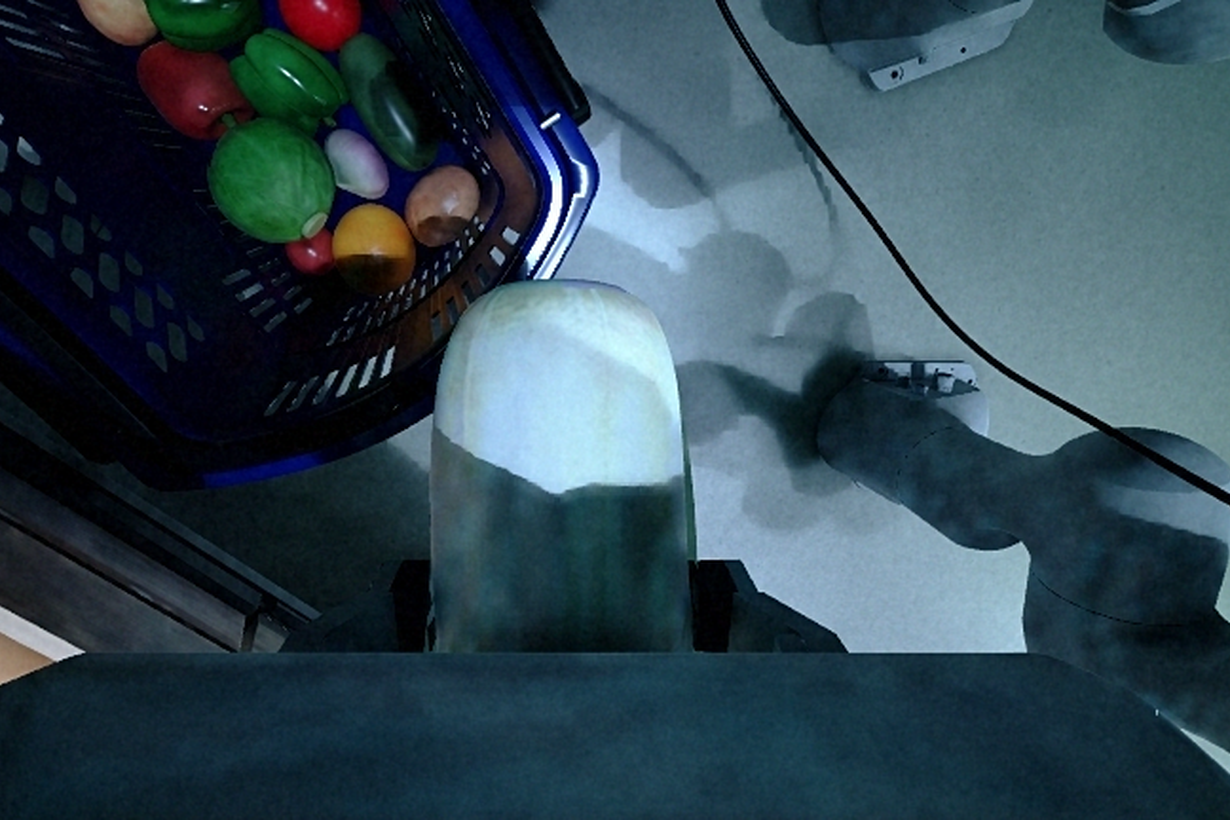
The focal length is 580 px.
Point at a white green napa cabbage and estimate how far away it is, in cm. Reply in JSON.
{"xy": [513, 428], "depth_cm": 12.0}
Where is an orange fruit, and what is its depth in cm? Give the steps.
Location: (372, 249)
Endpoints: (337, 267), (409, 231)
Span in pixels = √((409 - 337)² + (267 - 231)²) = 80 px
True span ≈ 7.8 cm
Distance = focal length × true span / span in pixels = 580 × 7.8 / 80 = 56.5 cm
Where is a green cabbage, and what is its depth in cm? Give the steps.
Location: (260, 152)
Endpoints: (246, 233), (298, 127)
Span in pixels = √((298 - 246)² + (233 - 127)²) = 118 px
True span ≈ 10.3 cm
Distance = focal length × true span / span in pixels = 580 × 10.3 / 118 = 50.6 cm
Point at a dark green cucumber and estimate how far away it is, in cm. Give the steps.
Location: (378, 80)
Endpoints: (361, 117), (417, 85)
Span in pixels = √((417 - 361)² + (117 - 85)²) = 64 px
True span ≈ 5.9 cm
Distance = focal length × true span / span in pixels = 580 × 5.9 / 64 = 53.5 cm
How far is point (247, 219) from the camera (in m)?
0.500
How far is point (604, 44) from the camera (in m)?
0.594
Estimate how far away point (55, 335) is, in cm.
30.4
